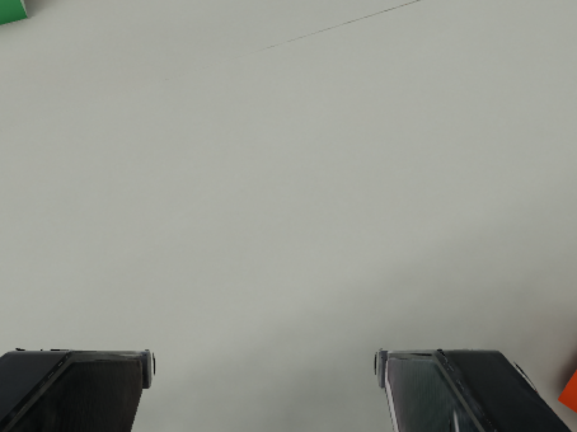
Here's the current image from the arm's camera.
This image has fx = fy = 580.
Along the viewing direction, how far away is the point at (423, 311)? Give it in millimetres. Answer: approximately 166 millimetres
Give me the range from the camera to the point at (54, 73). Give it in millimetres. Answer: approximately 261 millimetres
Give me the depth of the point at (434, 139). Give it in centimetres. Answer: approximately 21.5 centimetres
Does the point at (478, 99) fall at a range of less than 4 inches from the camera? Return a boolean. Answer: false
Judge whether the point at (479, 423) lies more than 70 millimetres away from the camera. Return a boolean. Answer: false
